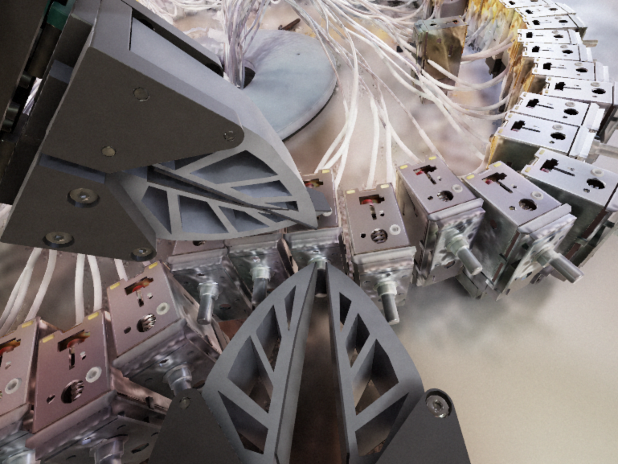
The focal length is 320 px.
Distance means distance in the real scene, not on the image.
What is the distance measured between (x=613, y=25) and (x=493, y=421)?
1.510ft

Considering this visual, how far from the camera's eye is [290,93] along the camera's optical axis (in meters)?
0.313

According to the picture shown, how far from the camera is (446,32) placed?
235mm

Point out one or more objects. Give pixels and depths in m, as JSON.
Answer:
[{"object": "silver box module", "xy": [554, 67], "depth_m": 0.176}]

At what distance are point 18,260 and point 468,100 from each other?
0.391m

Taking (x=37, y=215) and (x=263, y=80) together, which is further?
(x=263, y=80)

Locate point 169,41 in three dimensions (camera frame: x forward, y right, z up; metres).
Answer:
(0.083, -0.036, 0.051)

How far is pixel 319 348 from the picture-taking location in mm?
170

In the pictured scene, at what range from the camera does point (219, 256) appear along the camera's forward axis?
0.131 metres

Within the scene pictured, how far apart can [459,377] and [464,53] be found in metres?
0.347

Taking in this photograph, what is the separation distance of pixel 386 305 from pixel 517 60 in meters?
0.199

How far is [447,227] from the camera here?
12.5cm

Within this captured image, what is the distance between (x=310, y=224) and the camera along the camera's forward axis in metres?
0.129

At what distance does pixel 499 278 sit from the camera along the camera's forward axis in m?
0.139

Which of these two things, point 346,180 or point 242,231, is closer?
point 242,231

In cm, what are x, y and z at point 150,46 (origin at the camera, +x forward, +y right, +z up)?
(7.2, -3.6, 4.3)

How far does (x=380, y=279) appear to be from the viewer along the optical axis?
0.410 feet

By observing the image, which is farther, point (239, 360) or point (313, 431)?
point (313, 431)
